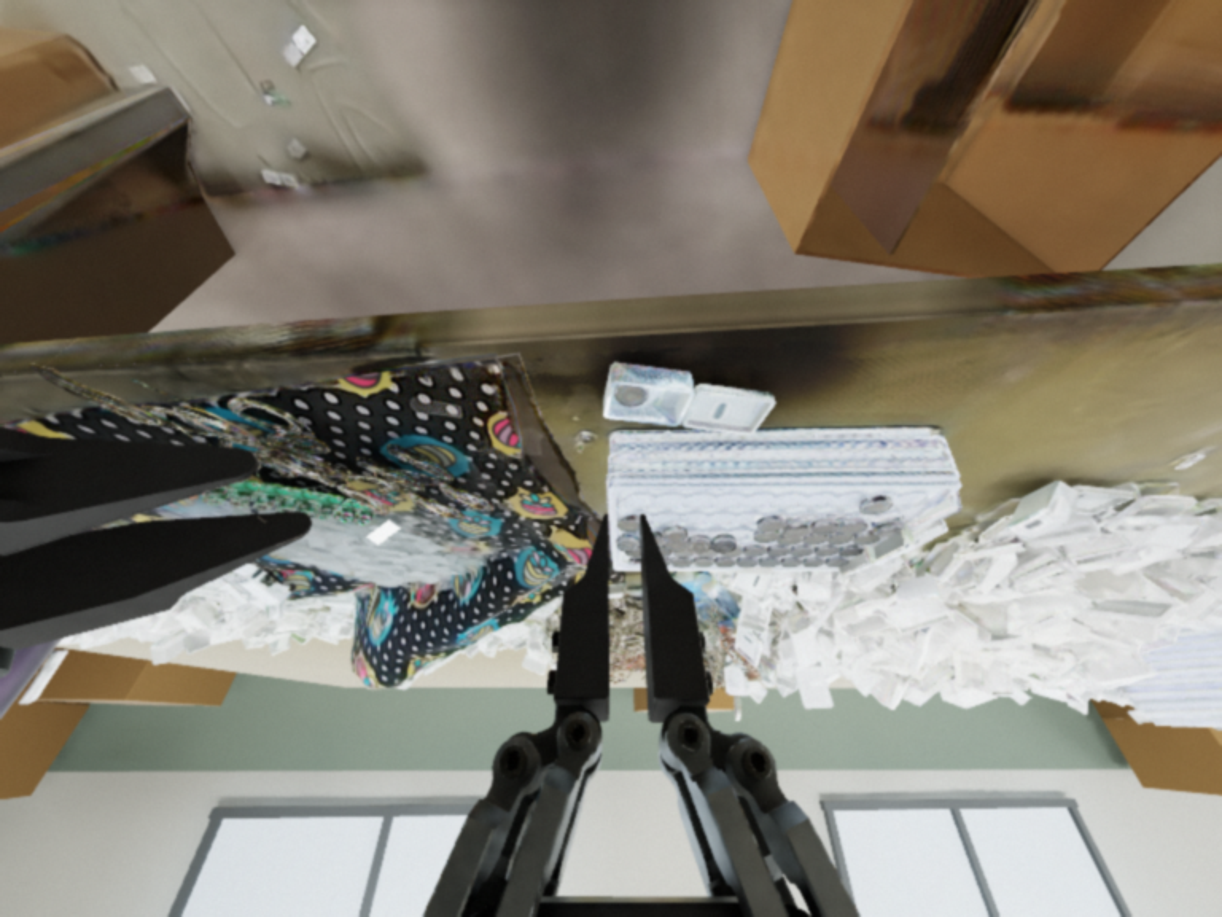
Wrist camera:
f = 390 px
What's the biggest dimension of the white case seen at <750, 405>? Answer in metres. Just the number.
=> 0.056
How far away from the viewer does the white case seen at <750, 405> sit? Answer in metres. Just the number.
=> 0.131
